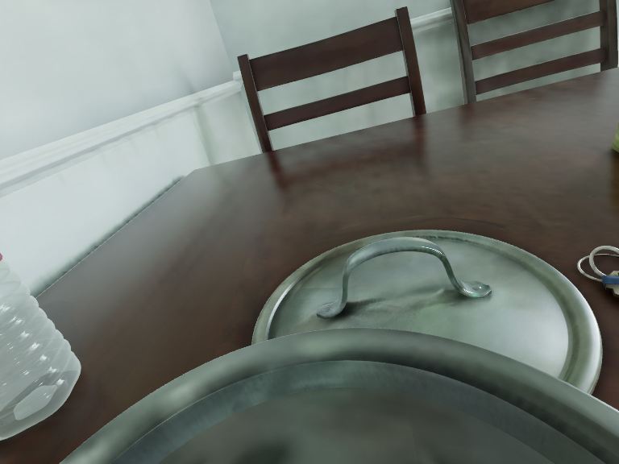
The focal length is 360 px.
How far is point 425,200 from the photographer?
35.1cm

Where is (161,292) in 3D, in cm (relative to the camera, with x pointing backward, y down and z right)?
(-32.6, 5.5, -13.5)

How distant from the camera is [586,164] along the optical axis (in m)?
0.332

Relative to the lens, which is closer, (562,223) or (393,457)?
(393,457)

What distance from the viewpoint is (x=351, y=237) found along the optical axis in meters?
0.325

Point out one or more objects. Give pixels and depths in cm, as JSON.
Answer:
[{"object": "key", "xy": [611, 281], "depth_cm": 19.6}, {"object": "chair", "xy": [321, 59], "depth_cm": 85.5}]

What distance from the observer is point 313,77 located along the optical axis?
3.928 feet

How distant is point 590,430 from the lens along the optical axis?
0.226 ft

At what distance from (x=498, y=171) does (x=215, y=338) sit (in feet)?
1.041

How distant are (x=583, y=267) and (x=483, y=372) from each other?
18.2 cm

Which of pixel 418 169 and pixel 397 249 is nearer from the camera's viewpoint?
pixel 397 249

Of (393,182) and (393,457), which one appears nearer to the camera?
(393,457)

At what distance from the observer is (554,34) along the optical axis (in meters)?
0.999

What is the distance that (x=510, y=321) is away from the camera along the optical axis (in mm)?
188

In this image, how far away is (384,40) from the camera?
82.8cm

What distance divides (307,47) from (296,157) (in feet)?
1.261

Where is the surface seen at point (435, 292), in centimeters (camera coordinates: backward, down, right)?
(-21.7, 3.7, 7.7)

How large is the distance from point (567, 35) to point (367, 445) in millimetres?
1378
